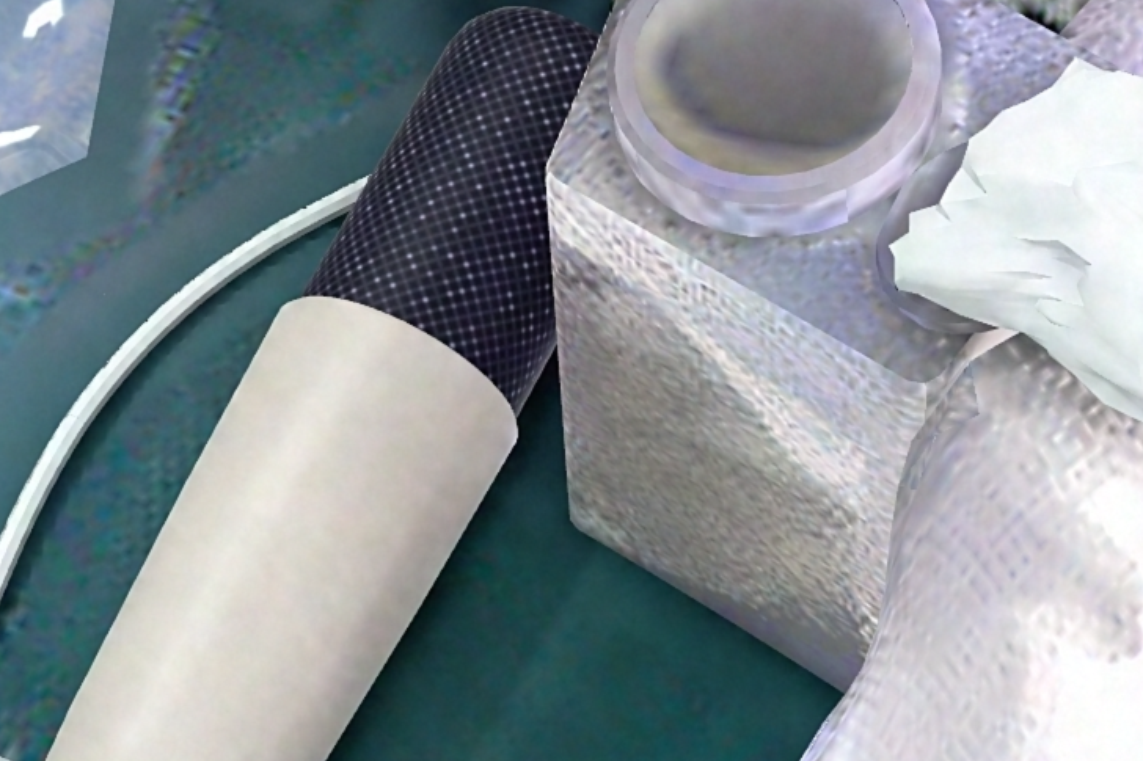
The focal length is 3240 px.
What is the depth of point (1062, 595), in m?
0.337
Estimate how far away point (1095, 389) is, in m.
0.327
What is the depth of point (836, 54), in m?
0.370
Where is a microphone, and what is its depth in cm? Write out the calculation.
Location: (198, 752)
Edges: (205, 445), (434, 579)
Span in pixels = √((434 - 205)² + (579 - 445)²) = 265 px
Actual span ≈ 3.3 cm
Distance = focal length × actual span / span in pixels = 3240 × 3.3 / 265 = 40.3 cm
